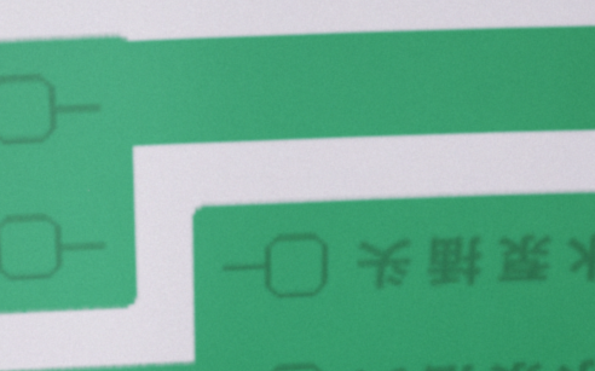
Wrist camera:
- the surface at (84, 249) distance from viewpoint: 9.4 cm
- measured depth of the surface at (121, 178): 9.3 cm
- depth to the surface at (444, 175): 9.5 cm
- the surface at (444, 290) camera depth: 9.7 cm
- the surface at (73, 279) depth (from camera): 9.4 cm
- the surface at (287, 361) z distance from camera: 9.8 cm
